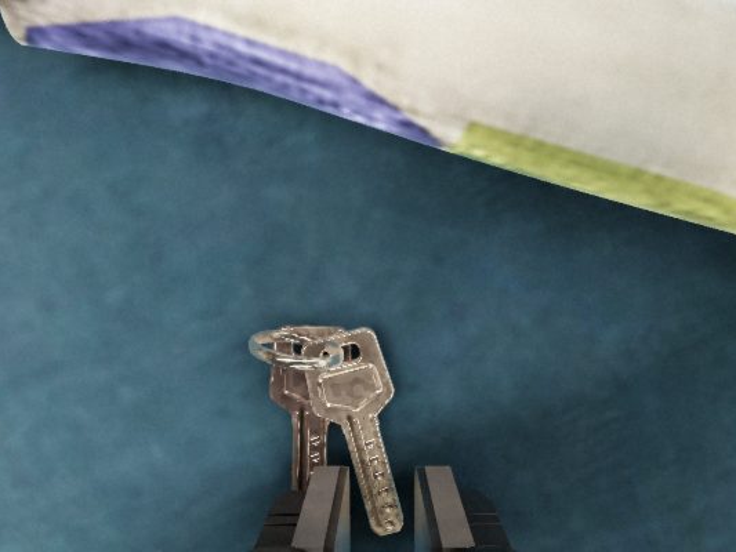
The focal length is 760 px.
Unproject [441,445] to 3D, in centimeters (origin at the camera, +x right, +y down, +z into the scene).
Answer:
(1.5, 3.5, 15.8)

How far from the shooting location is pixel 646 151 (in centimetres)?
11.7

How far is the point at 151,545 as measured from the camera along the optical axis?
16.0 cm

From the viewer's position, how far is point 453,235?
0.500 feet

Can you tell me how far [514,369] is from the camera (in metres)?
0.156

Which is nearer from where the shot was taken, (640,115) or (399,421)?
(640,115)

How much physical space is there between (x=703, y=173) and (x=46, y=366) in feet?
0.419

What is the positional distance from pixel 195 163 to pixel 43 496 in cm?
7.6

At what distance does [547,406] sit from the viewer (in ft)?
0.515

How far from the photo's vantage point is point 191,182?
151 millimetres

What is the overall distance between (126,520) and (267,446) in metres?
0.034

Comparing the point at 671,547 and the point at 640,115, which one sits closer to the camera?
the point at 640,115

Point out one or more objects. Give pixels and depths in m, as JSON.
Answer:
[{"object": "silver keys", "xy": [340, 378], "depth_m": 0.152}]

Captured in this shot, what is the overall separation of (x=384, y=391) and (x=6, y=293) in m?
0.078

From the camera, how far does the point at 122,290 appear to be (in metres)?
0.153

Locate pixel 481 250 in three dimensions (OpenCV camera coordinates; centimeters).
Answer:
(2.3, -0.5, 15.3)

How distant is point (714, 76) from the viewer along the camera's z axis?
4.39 inches
